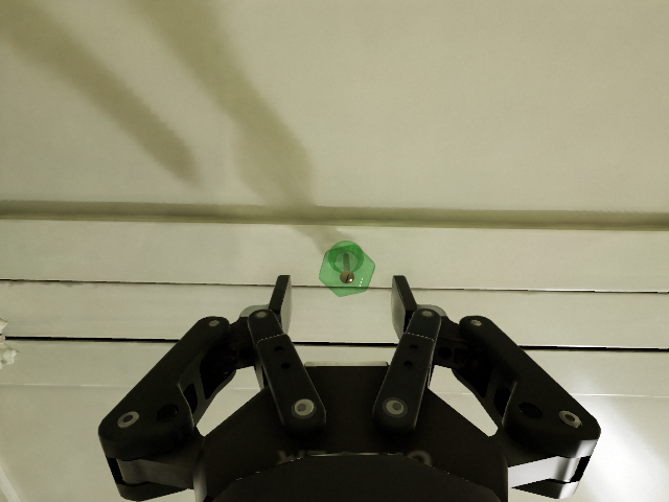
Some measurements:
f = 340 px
distance from camera to the spot at column 94, row 186 = 8 in.
depth of the spot at column 419, row 170 = 8 in.
the spot at column 296, row 346 distance to camera = 10 in.
